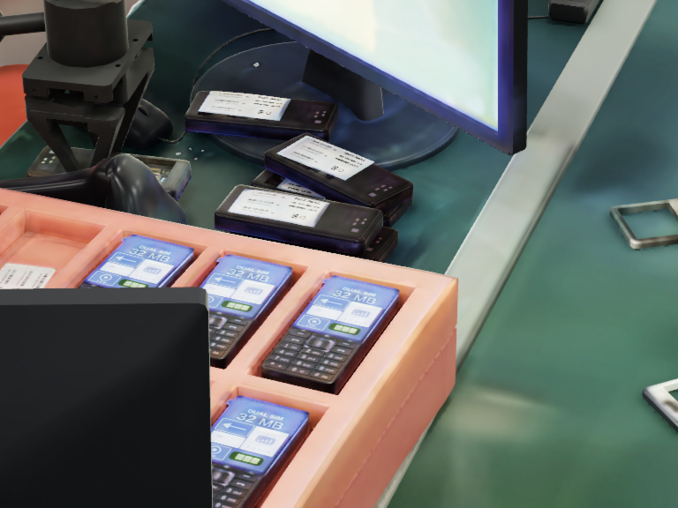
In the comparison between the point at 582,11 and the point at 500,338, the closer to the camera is the point at 500,338.
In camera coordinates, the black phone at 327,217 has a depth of five feet.
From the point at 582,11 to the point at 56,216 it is two feet.
